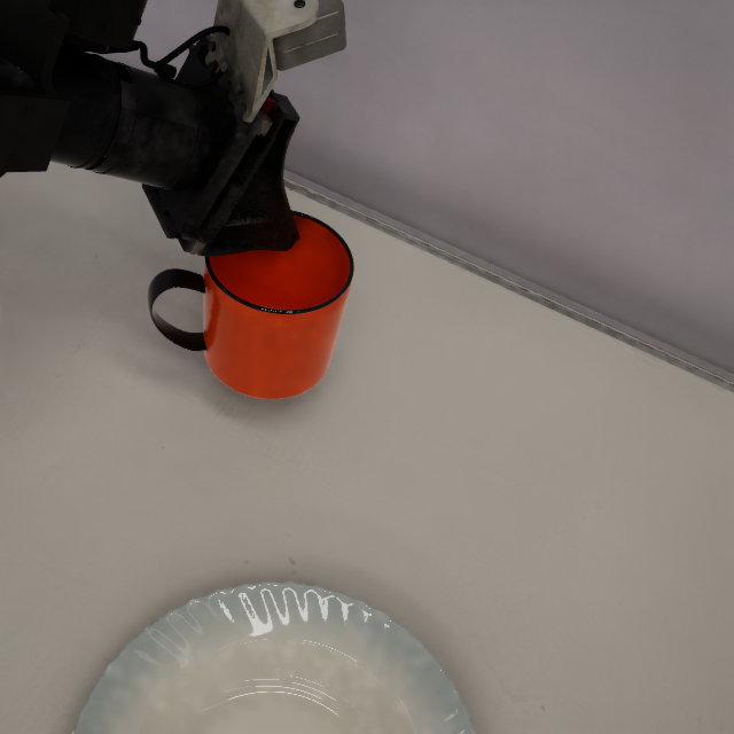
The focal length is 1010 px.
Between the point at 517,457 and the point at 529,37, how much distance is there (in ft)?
0.934

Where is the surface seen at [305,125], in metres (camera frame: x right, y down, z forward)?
(-0.050, -0.197, 0.818)

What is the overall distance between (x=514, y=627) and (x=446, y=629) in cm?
4.3

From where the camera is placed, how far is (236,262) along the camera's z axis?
0.649 m

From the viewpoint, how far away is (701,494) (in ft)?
2.296

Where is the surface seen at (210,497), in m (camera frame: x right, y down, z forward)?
(-0.099, 0.083, 0.638)

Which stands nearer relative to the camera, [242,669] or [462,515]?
[242,669]

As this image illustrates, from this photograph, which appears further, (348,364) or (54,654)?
(348,364)

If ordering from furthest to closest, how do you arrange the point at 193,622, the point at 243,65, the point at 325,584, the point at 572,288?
the point at 572,288 > the point at 325,584 > the point at 193,622 > the point at 243,65

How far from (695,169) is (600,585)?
29.0 centimetres

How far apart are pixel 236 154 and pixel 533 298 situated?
1.176 ft

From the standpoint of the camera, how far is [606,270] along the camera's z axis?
2.582 ft

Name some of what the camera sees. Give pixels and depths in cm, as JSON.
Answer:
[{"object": "orange mug", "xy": [298, 305], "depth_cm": 68.4}]

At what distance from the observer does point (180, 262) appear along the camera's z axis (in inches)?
29.65

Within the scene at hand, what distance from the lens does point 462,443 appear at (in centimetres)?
69.4

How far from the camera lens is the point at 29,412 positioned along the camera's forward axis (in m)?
0.654

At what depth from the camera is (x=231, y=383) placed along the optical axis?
63.3 cm

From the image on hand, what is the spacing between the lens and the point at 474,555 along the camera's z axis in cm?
64.3
